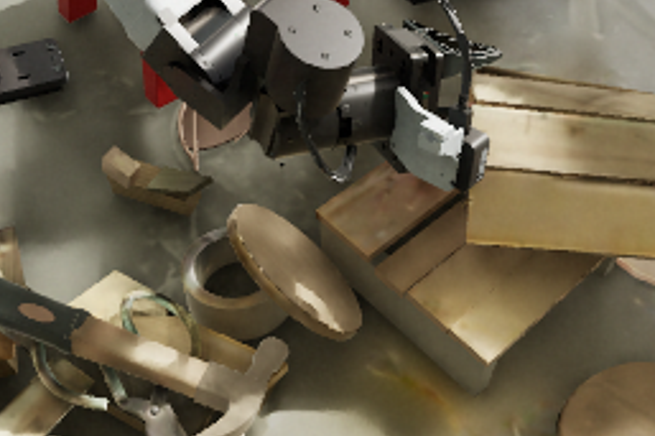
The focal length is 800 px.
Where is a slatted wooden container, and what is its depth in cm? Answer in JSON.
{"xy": [579, 146], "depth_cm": 63.9}
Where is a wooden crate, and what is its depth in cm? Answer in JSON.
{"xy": [465, 332], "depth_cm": 68.9}
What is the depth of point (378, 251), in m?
0.732
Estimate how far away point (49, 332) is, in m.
0.644
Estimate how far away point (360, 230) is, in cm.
73.7
